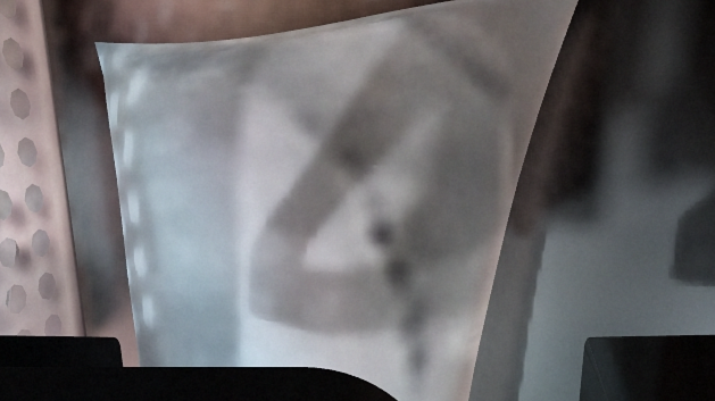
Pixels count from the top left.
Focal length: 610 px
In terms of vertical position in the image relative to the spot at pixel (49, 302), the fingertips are further down.
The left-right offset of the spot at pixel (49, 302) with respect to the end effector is 8.6 cm left.
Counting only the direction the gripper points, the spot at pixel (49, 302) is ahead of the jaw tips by 6.0 cm.
